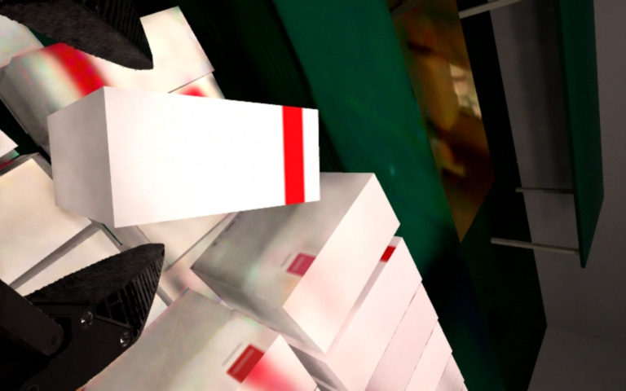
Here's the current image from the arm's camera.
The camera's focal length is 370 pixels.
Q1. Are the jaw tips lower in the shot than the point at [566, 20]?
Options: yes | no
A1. yes

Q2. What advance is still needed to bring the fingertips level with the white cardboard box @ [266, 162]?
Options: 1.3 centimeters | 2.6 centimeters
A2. 2.6 centimeters

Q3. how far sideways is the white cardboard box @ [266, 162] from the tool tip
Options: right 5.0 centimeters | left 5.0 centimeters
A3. right 5.0 centimeters

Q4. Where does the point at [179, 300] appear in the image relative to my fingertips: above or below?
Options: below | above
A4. below

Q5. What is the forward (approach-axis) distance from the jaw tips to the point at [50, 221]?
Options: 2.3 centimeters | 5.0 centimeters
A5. 5.0 centimeters

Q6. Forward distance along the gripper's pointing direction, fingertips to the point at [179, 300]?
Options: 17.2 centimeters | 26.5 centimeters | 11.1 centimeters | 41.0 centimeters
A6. 11.1 centimeters

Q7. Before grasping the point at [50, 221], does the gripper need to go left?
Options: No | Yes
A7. Yes

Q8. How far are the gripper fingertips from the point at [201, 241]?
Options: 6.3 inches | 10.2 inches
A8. 6.3 inches

